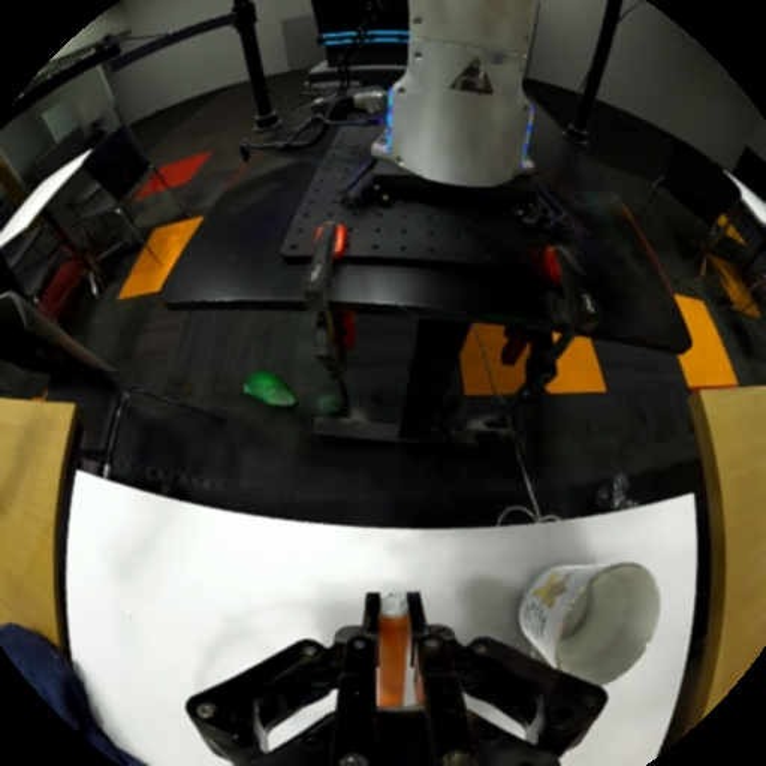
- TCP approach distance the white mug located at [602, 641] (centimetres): 2
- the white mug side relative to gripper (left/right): right
